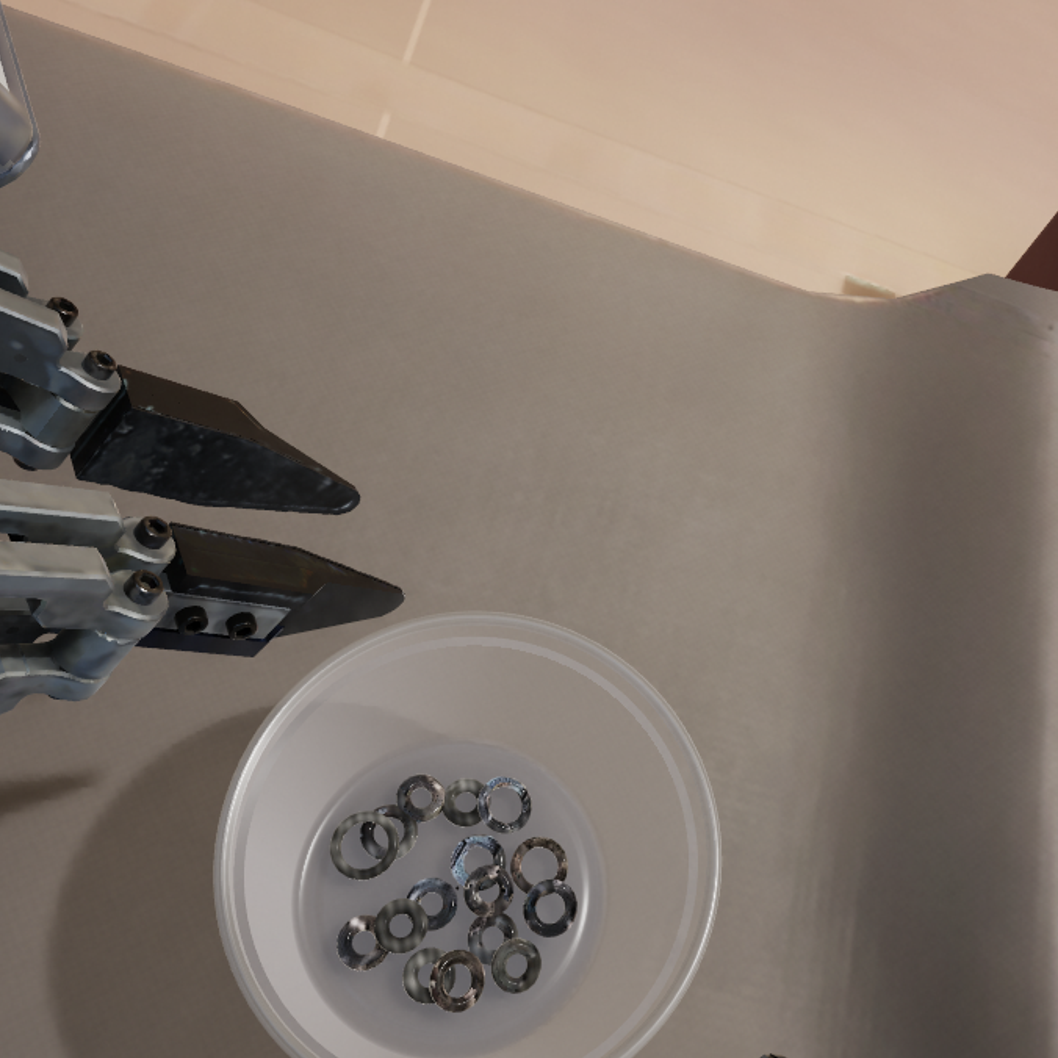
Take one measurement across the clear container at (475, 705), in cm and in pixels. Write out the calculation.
Actual size ~ 12.2 cm
Edge pixels: (212, 867), (721, 867)
Size in the image = 721 - 212 = 509 px
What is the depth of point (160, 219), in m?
0.400
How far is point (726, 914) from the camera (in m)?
0.339
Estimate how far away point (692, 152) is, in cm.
75.2
